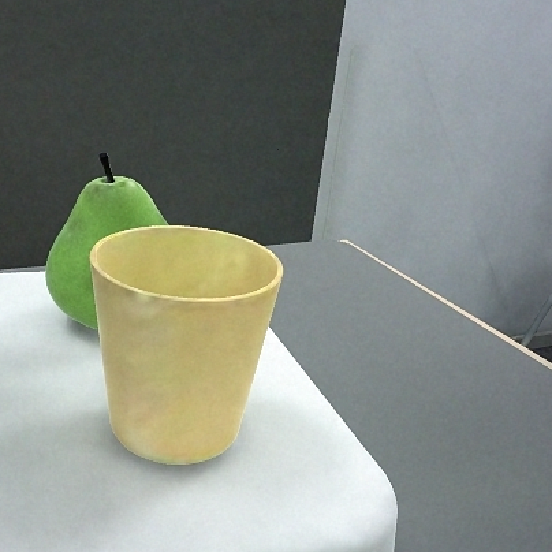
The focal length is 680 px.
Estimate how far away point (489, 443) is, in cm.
47.1
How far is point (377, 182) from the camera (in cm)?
179.8
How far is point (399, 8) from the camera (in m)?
1.614
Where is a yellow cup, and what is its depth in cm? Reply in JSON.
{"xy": [168, 317], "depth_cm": 23.5}
